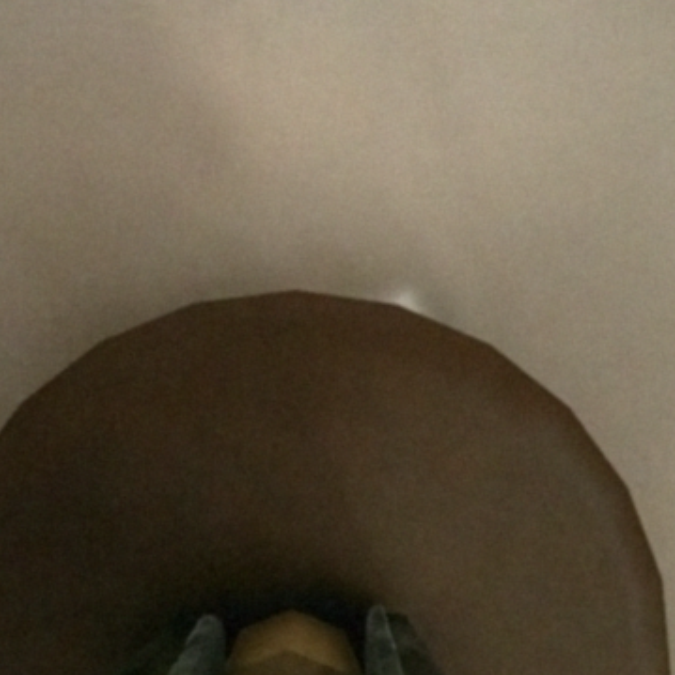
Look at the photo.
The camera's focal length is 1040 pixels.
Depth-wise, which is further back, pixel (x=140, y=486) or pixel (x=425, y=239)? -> Pixel (x=425, y=239) is more distant.
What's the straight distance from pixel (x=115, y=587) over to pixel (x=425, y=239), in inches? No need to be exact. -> Best guess: 4 in.
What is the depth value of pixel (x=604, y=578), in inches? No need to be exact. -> It's roughly 6 in from the lens.
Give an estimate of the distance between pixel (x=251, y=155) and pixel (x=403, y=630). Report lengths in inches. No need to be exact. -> My estimate is 4 in.
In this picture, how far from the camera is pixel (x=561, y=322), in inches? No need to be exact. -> Maybe 8 in.
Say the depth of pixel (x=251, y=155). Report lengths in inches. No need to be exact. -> Pixel (x=251, y=155) sits about 8 in away.
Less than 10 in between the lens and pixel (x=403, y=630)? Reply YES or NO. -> YES
